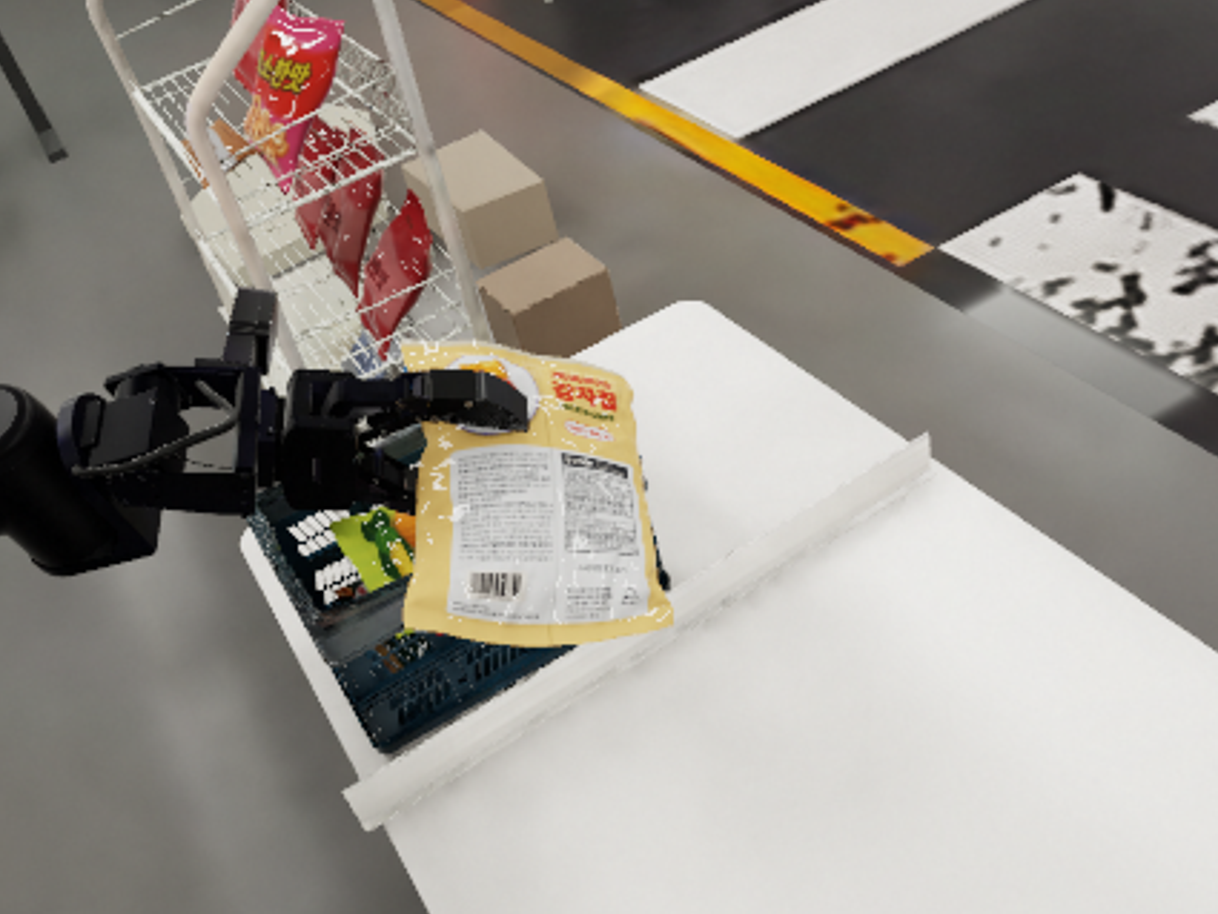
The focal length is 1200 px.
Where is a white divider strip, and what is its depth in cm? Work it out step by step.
Location: (382, 797)
Opposite edges: (355, 811), (930, 457)
Size in pixels = sqrt((930 - 355)^2 + (811 - 457)^2) = 675 px
True size ≈ 59.9 cm
Distance = focal length * true size / size in pixels = 1200 * 59.9 / 675 = 106.5 cm
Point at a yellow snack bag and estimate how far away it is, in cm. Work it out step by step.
Location: (568, 531)
Opposite edges: (415, 494), (644, 492)
Size in pixels = sqrt((644 - 415)^2 + (494 - 492)^2) = 229 px
True size ≈ 15.6 cm
Distance = focal length * true size / size in pixels = 1200 * 15.6 / 229 = 81.7 cm
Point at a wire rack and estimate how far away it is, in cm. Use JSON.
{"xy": [233, 53], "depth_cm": 133.3}
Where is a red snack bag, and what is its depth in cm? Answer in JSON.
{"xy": [348, 222], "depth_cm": 178.4}
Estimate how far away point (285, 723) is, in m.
2.122
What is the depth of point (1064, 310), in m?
2.425
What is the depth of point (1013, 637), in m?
0.959
